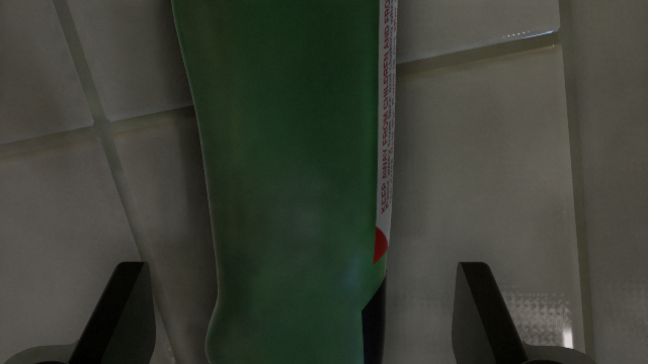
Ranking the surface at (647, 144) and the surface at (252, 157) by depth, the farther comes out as the surface at (647, 144).
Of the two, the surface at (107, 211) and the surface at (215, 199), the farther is the surface at (107, 211).
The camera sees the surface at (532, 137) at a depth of seventeen centimetres.
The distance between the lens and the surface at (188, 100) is sixteen centimetres.
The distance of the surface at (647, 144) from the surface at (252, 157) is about nine centimetres.
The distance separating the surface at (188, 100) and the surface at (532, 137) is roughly eight centimetres.
